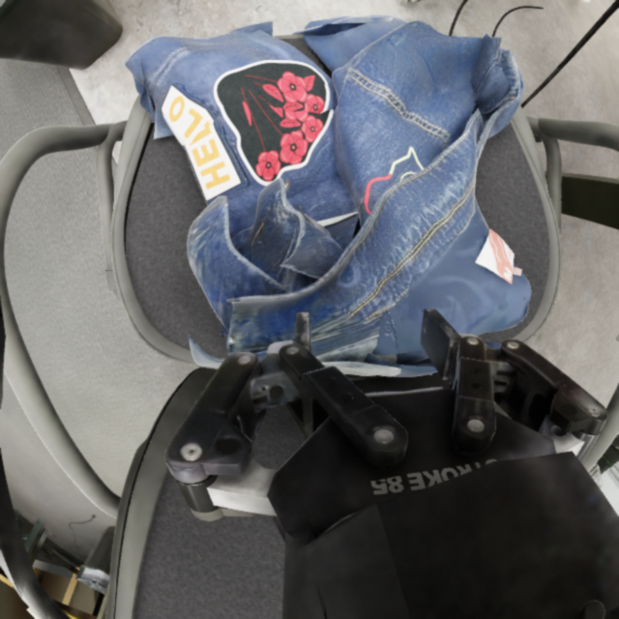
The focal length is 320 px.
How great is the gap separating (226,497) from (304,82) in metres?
0.334

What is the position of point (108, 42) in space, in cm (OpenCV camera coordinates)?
(-54.2, -72.2, 51.8)

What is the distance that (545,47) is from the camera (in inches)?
21.20

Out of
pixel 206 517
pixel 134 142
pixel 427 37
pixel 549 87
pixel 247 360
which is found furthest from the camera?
pixel 549 87

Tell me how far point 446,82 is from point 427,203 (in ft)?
0.514

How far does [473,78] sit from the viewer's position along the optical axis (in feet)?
0.760

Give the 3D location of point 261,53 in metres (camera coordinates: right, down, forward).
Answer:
(-0.048, -0.259, 0.247)

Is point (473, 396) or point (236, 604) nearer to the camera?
point (473, 396)

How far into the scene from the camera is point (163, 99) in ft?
0.835

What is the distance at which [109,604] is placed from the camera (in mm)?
160

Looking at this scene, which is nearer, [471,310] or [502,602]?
[502,602]

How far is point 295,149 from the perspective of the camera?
27.7 cm

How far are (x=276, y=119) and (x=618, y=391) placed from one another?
1.368 feet

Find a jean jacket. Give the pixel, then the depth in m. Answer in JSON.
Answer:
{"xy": [303, 134], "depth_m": 0.273}

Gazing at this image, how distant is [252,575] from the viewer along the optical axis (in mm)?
212

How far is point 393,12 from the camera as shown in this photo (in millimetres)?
546

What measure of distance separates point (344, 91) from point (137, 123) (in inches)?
9.13

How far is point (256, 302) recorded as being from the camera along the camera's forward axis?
0.660ft
